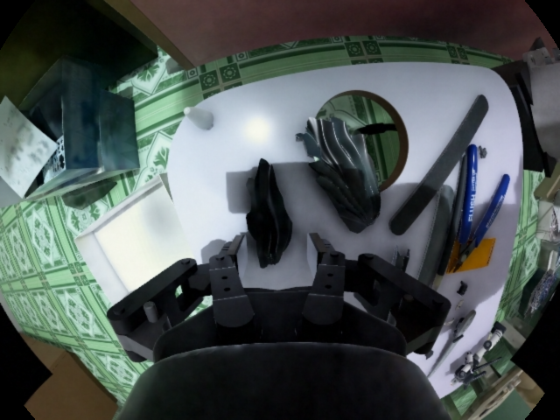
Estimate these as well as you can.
Is the open blue box near [56, 140] more remote from the camera than the dark grey sanding stick near [420, 199]? Answer: yes
Would you say the blue side cutters near [472, 159] or the spot at [453, 317] is farther from the camera? Answer: Ranking the blue side cutters near [472, 159] and the spot at [453, 317] by depth, the farther comes out as the spot at [453, 317].
Is the spot at [49, 247] or the spot at [482, 170] the nearer one? Answer: In the comparison between the spot at [49, 247] and the spot at [482, 170], the closer to the camera is the spot at [482, 170].
Would the spot at [232, 31] be more than 14 centimetres from the camera in this shot? Answer: yes
Range to the spot at [73, 104]? Round it. Answer: Seen from the camera, the spot at [73, 104] lies at a depth of 21 centimetres.
distance camera the spot at [56, 321]
Round it. Answer: The scene depth at the spot at [56, 321] is 53 centimetres.
Give me the depth of the spot at [131, 226]. Round it. Answer: From the lens, the spot at [131, 226] is about 43 centimetres away.
